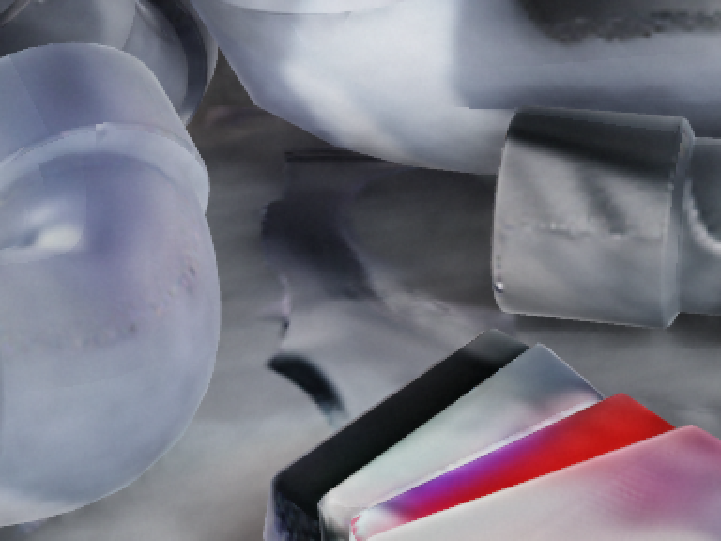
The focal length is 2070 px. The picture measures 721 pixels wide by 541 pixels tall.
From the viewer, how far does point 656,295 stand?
0.38 meters

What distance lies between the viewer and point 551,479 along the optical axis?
0.29 metres

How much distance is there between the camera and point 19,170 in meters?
0.35

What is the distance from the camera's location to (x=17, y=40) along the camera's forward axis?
1.295 ft

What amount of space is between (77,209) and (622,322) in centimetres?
10.8

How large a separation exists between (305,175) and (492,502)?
0.18 m

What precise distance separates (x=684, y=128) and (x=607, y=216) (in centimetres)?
2.4

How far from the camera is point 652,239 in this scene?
372mm

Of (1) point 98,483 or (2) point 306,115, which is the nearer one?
(1) point 98,483

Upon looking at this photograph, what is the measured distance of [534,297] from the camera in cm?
38.5

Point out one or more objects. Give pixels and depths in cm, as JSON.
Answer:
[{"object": "pipe coupling", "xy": [639, 200], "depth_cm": 37.2}]

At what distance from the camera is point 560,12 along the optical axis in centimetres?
40.3

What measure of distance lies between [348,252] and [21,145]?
0.322 ft

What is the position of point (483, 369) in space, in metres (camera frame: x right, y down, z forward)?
(0.020, 0.016, 0.340)

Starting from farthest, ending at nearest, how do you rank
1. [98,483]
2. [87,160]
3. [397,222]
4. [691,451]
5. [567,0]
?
[397,222] > [567,0] > [87,160] > [98,483] > [691,451]

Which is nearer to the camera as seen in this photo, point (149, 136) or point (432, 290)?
point (149, 136)

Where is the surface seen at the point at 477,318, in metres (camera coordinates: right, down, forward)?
(0.023, 0.009, 0.404)

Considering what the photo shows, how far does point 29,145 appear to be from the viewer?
0.35 metres
